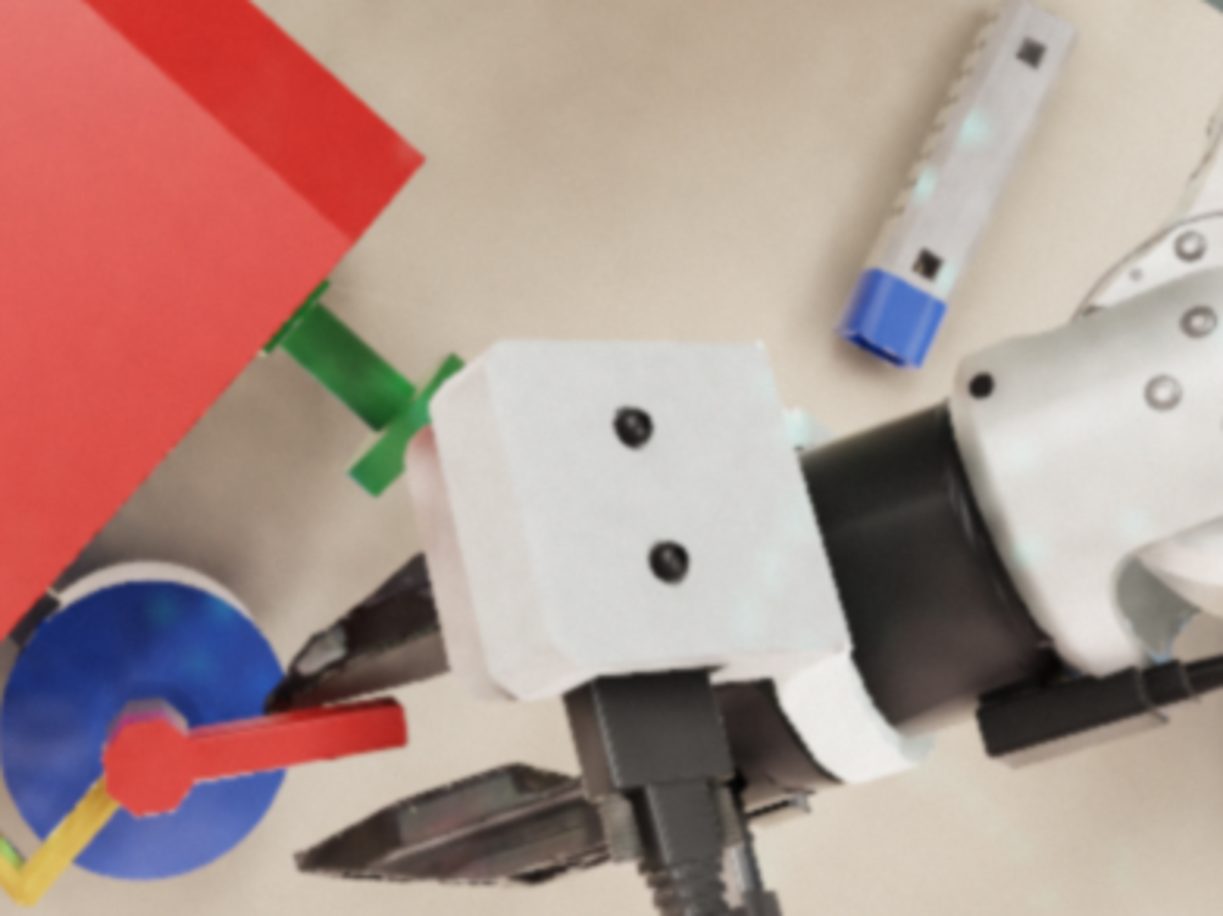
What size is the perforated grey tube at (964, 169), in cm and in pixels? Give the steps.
Actual size ≈ 9.2 cm
Edges: (873, 356), (1043, 9)
Size in pixels = √((1043 - 873)² + (356 - 9)²) = 386 px
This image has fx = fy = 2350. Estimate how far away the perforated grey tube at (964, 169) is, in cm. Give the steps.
Distance from the camera = focal length · actual size / size in pixels = 2350 · 9.2 / 386 = 56.0 cm
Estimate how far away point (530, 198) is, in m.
0.55
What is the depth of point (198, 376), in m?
0.40
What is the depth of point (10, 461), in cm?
39.1
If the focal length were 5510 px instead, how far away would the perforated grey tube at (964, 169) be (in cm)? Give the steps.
Distance from the camera = focal length · actual size / size in pixels = 5510 · 9.2 / 386 = 131.3 cm
